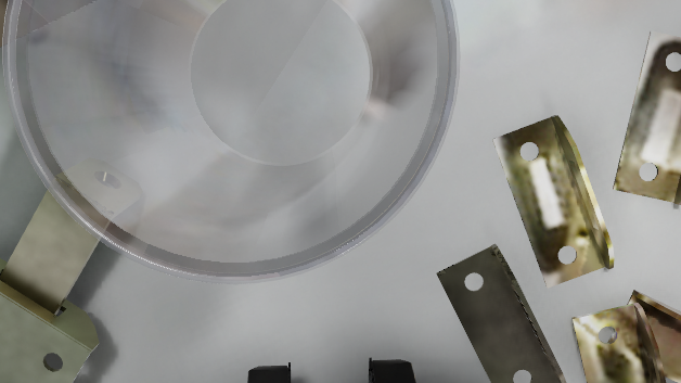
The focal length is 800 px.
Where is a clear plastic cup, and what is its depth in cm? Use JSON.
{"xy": [172, 29], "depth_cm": 18.0}
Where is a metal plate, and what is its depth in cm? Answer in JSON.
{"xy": [491, 319], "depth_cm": 20.1}
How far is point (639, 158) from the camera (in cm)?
19.8
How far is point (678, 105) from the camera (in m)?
0.197
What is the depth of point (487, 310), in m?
0.201
